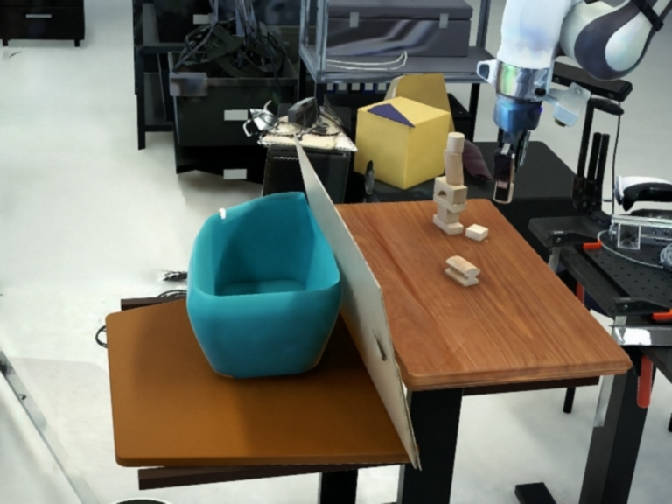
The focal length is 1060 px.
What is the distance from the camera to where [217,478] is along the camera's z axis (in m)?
1.504

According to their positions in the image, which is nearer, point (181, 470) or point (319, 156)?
point (181, 470)

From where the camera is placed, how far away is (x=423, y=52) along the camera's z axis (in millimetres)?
3504

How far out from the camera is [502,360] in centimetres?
151.3

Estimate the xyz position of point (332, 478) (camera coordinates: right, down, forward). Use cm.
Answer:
(-0.8, 46.9, 219.5)

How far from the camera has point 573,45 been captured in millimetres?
1564

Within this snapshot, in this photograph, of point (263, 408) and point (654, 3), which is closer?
point (654, 3)

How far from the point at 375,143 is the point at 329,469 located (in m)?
1.557

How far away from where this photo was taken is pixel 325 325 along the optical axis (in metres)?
1.629

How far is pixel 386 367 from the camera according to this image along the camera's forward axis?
1.490 meters

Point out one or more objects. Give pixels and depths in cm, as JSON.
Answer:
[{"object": "coiled grey cable", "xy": [664, 255], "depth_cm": 190.0}, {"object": "wooden block", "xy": [468, 276], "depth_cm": 170.5}, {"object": "yellow cube", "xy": [420, 130], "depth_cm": 291.2}, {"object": "teal tub", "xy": [248, 288], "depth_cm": 195.8}, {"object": "cardboard sheet", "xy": [363, 288], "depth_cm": 149.6}]

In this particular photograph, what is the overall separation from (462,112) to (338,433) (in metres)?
2.138

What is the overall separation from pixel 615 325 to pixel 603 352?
0.539 feet

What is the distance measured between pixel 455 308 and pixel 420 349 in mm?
144

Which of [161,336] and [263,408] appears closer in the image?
[263,408]

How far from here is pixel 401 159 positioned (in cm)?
291.9

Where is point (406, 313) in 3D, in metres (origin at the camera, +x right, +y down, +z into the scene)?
(0.108, 0.094, 1.620)

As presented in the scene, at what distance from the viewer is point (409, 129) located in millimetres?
2873
